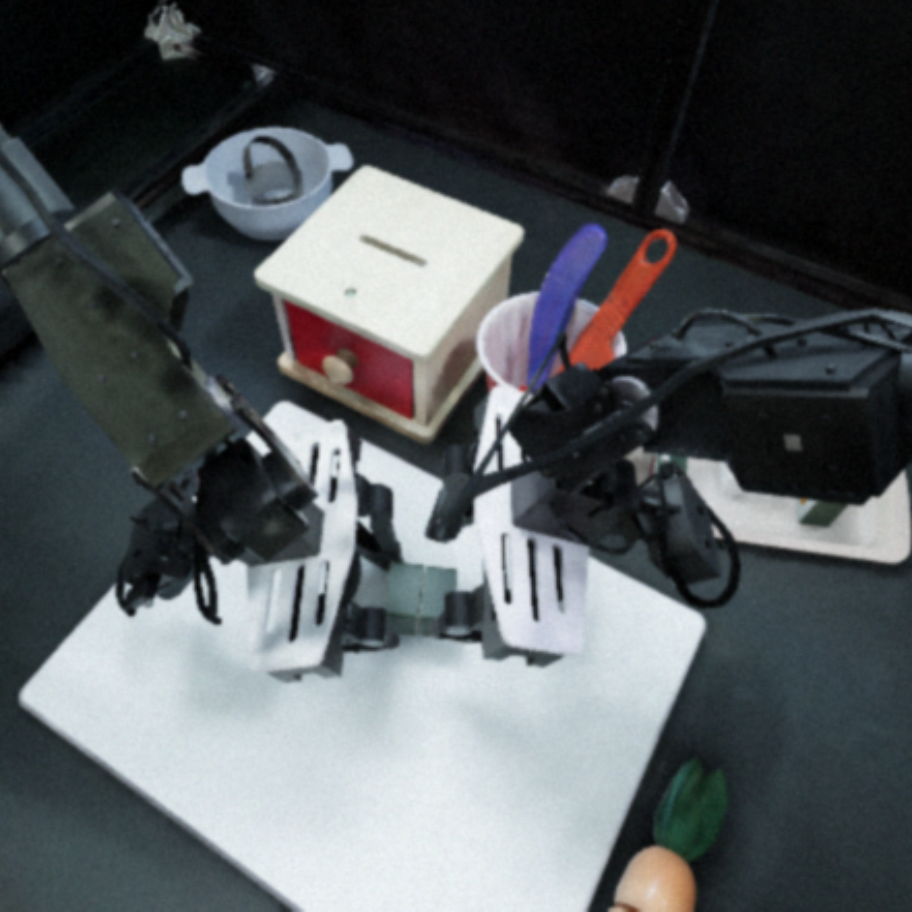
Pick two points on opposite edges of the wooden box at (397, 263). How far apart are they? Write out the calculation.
Physical size ≈ 18.0 cm
Edge pixels: (331, 396), (433, 192)
Size in the image = √((433 - 331)² + (396 - 192)²) = 228 px
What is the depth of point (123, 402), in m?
0.338
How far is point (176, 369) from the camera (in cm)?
33.9
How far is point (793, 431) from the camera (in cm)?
24.6
